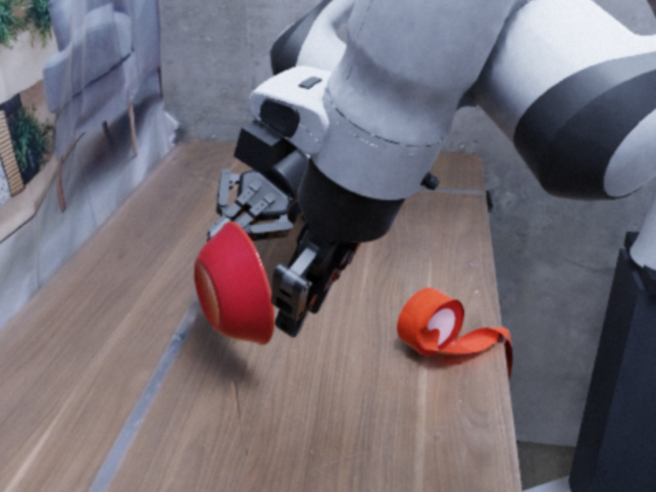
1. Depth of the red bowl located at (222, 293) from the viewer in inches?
33.5in
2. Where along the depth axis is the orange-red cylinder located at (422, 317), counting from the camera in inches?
37.8in
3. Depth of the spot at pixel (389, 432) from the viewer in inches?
34.2in
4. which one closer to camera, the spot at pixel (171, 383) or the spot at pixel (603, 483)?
The spot at pixel (171, 383)
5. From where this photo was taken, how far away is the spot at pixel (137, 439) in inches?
33.8in
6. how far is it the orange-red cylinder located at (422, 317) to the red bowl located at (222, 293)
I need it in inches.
10.9in
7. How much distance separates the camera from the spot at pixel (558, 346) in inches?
74.7in
